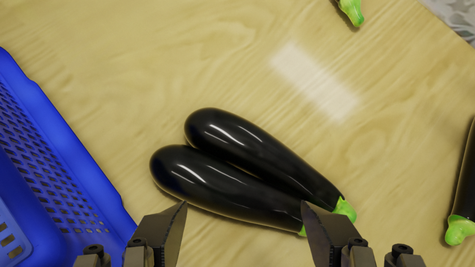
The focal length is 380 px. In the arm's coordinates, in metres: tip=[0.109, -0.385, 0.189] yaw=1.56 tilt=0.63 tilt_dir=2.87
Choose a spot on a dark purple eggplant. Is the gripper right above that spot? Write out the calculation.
Dark purple eggplant: pixel (219, 193)
Spot straight below the gripper: (212, 239)
Gap right in the picture ≈ 0.000 m
Gap up in the picture ≈ 0.028 m
Picture right, in the arm's axes = (cos(yaw), sin(yaw)) = (cos(1.56), sin(1.56)) = (0.011, 1.000)
Picture up, in the arm's axes = (-sin(yaw), cos(yaw)) = (-1.000, 0.011)
Move = gap right × picture right + gap up × picture up = 0.000 × (0.011, 1.000) + 0.028 × (-1.000, 0.011) = (-0.028, 0.000) m
Goal = tip + move = (0.109, -0.385) + (-0.028, 0.000) = (0.081, -0.385) m
Length of the move = √((-0.028)² + 0.000²) = 0.028 m
Lined up (within 0.02 m)? 0.028 ≥ 0.02, so no
